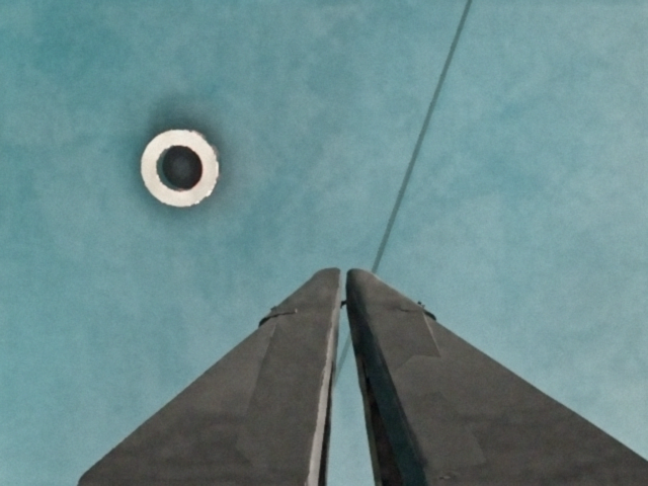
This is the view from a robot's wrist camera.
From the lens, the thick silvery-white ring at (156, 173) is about 0.232 metres away.
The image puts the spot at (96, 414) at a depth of 0.257 metres.
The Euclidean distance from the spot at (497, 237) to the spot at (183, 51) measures 0.124 metres.
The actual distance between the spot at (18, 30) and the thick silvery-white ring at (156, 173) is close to 0.066 metres.
